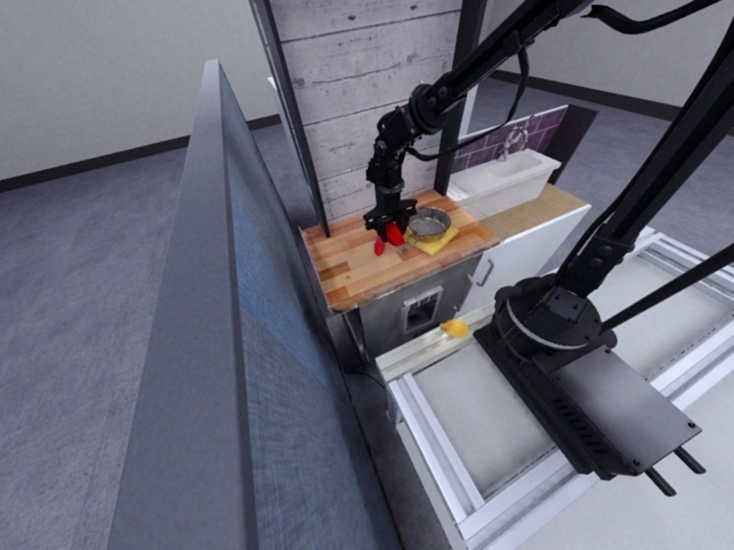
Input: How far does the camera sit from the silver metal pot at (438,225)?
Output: 53.6 cm
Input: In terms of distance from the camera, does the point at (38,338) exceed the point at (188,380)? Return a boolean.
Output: true
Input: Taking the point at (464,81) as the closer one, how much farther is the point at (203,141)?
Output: 17.7 cm
